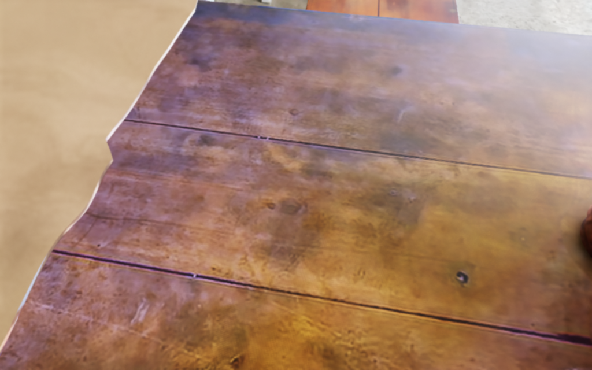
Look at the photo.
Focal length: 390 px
I need to know which is nearer the camera, the point at 124,111 or the point at 67,212. Answer: point at 67,212
Compute the depth of the point at 83,207 in camera coordinates. (Unit: meters) A rough figure will do. Just the number. Answer: 0.17
Could you work out the distance between the point at 55,135 and the point at 124,111? (Unit: meters) A rough figure will do. Just the number. Answer: 0.03
From where this photo was taken, how far away is the point at 2,268? (Unit: meters) A rough figure will do. Just the number. Answer: 0.15
